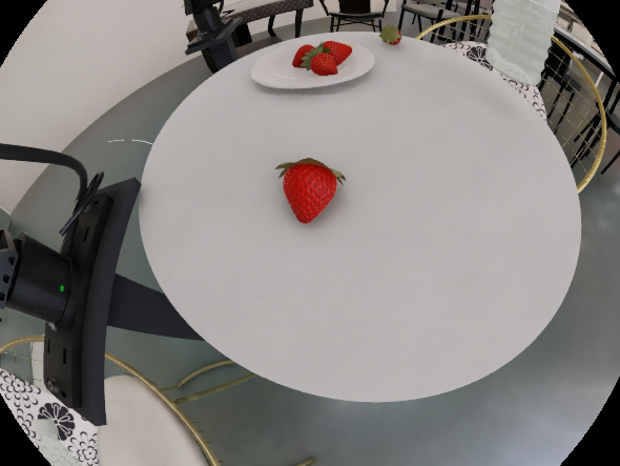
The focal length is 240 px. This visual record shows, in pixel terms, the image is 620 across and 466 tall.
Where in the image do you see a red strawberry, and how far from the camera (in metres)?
(308, 179), 0.134 metres

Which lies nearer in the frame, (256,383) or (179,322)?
(179,322)

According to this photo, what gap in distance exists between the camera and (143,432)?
0.23 metres

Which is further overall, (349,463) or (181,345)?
(181,345)

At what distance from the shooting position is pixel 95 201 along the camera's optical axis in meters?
0.16

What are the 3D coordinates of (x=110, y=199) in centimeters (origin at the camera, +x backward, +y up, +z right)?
(-16.8, 3.1, -18.7)

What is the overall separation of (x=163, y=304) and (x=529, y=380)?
3.842 feet

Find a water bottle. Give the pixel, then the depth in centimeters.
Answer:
(513, 63), 12.9 centimeters

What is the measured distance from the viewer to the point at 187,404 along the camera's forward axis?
0.66m

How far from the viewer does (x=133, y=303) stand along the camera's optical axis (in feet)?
0.62

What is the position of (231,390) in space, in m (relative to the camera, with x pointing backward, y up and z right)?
(-0.686, -0.560, -0.274)

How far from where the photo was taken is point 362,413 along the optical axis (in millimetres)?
608

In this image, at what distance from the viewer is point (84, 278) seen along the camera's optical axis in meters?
0.13

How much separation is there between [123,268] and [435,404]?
150.0cm

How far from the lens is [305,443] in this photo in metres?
0.58

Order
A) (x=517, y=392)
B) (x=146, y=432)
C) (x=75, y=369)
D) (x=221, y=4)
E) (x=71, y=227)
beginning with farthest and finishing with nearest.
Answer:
(x=517, y=392), (x=221, y=4), (x=146, y=432), (x=71, y=227), (x=75, y=369)

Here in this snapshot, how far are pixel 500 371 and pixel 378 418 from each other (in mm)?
483

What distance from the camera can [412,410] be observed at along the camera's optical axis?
0.58 metres

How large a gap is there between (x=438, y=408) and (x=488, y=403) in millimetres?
210
